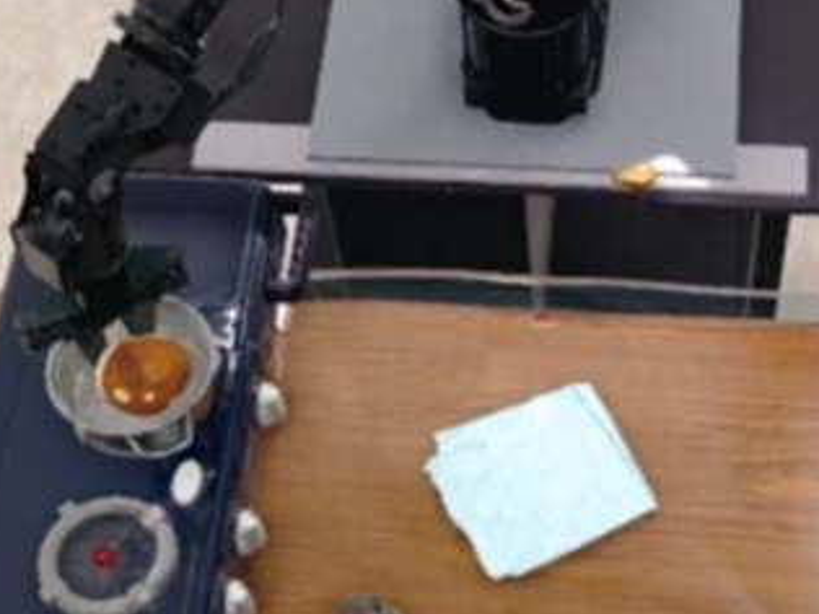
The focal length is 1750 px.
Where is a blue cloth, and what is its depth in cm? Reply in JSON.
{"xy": [532, 472], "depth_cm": 110.6}
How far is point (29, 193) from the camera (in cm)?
91.2
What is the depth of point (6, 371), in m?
1.09
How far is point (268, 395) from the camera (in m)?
1.09
